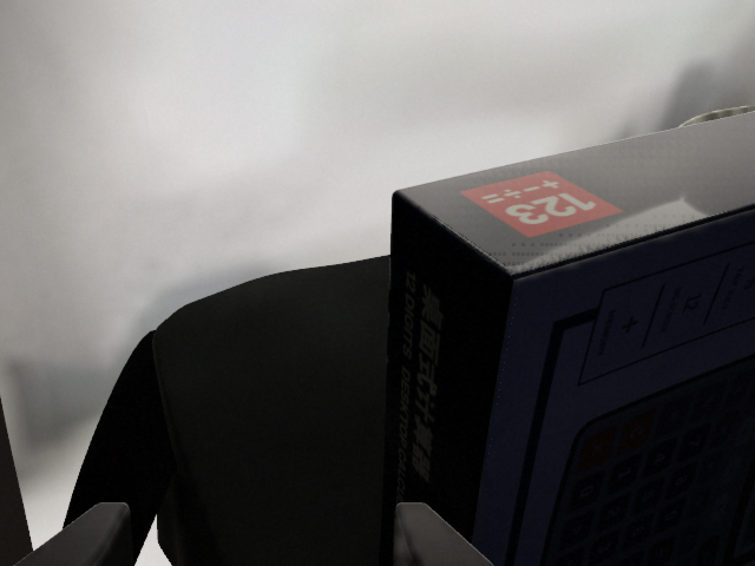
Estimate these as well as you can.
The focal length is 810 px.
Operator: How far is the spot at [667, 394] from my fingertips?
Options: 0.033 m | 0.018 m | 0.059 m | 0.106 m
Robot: 0.106 m
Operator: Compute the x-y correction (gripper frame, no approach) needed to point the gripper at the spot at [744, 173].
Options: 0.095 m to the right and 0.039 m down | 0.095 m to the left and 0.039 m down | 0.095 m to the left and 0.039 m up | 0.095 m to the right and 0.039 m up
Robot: 0.095 m to the right and 0.039 m up
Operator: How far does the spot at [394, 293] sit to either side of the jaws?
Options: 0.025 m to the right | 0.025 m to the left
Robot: 0.025 m to the right
